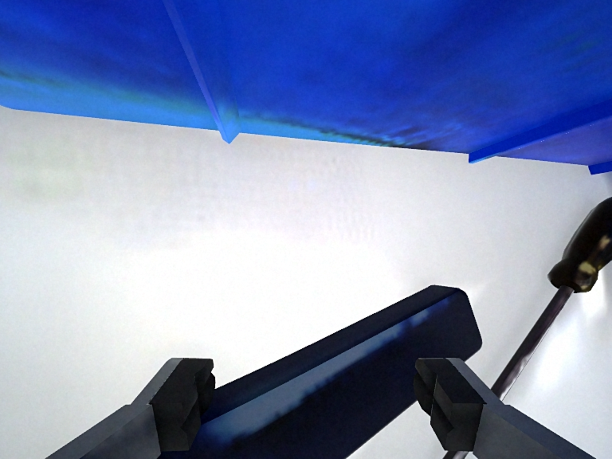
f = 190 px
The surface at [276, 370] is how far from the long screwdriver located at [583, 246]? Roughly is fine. 9 in.
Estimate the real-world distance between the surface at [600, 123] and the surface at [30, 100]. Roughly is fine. 10 in.
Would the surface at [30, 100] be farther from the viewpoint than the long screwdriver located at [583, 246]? Nope.
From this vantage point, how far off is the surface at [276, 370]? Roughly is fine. 3 in.
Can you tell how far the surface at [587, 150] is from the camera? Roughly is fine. 5 in.
